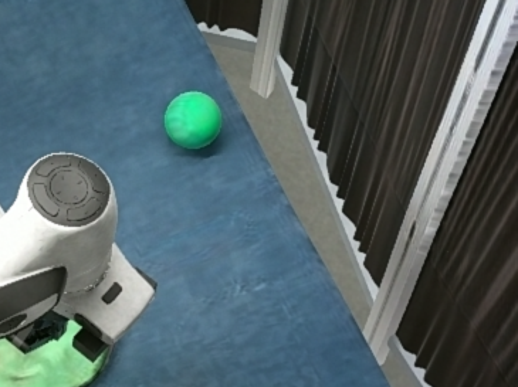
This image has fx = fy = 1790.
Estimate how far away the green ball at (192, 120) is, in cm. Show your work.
Physical size ~ 6.2 cm
Opposite edges: (164, 120), (221, 120)
Size in the image = 221 - 164 = 57 px
Depth = focal length * physical size / size in the image = 1790 * 6.2 / 57 = 194.7 cm
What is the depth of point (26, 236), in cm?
146.5
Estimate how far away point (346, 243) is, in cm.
263.5
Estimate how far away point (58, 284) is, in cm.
149.8
